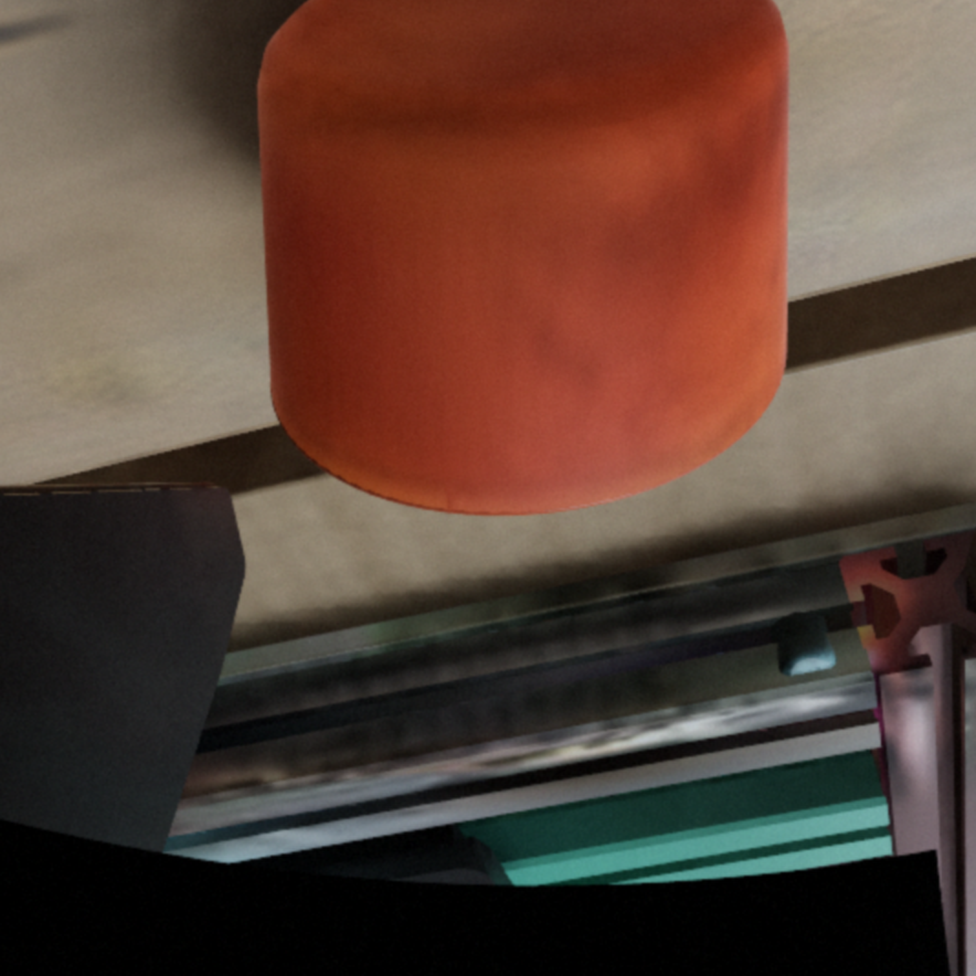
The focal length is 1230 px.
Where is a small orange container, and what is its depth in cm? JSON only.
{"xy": [552, 123], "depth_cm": 12.3}
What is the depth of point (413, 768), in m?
0.342
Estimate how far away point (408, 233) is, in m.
0.130
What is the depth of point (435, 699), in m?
0.364
